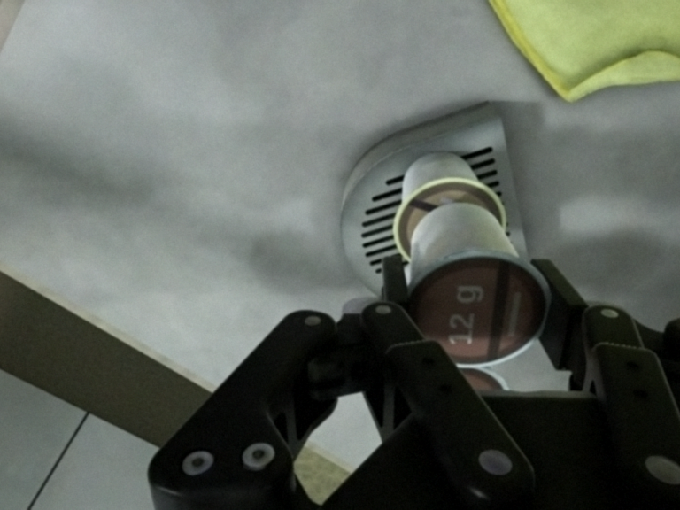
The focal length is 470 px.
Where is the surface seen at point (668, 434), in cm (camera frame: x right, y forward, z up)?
(5.5, 7.6, -3.0)

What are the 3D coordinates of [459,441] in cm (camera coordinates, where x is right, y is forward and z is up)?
(2.0, 7.6, -3.0)

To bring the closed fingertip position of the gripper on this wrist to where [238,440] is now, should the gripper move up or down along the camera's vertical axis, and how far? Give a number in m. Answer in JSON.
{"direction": "down", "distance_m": 0.023}

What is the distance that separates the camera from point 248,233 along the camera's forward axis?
300mm

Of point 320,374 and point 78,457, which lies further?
point 78,457

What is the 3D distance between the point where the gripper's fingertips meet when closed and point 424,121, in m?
0.12

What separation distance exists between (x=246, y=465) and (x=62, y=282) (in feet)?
1.01

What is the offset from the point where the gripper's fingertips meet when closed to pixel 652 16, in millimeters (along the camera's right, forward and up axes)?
(97, 37, 118)

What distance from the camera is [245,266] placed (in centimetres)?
31.5

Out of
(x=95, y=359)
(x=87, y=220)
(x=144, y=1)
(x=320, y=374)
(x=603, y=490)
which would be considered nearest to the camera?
(x=603, y=490)

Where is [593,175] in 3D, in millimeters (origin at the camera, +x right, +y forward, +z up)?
(146, 263, 45)

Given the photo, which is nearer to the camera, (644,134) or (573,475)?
(573,475)

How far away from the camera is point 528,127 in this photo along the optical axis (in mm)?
251

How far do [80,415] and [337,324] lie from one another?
1.77 meters

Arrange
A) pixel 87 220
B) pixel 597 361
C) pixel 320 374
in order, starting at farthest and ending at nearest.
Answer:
pixel 87 220 > pixel 320 374 > pixel 597 361

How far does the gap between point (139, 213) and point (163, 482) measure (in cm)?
24.9

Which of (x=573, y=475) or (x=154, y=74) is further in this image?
(x=154, y=74)

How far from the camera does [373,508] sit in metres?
0.07

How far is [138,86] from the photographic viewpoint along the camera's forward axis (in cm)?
25.5

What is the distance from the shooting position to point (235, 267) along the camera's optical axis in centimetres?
31.6

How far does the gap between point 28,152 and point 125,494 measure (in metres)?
1.58

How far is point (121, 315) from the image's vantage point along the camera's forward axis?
1.134 ft

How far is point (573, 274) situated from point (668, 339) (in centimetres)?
19.9

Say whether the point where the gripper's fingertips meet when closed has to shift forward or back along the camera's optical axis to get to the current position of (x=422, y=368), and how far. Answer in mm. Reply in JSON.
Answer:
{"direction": "back", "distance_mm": 76}

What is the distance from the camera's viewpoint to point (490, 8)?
0.22 m

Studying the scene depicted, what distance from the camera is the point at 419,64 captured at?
23.8 centimetres

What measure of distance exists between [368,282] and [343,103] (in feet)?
0.33
